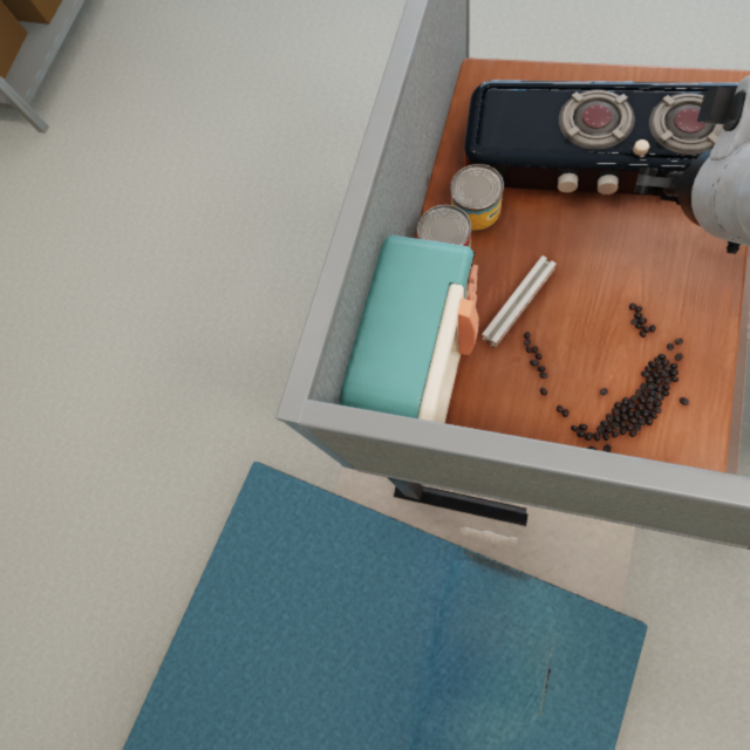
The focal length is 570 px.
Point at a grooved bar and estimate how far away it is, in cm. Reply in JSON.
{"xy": [493, 338], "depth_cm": 71.7}
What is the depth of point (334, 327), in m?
0.538
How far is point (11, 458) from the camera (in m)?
1.602
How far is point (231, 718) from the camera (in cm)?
128.1
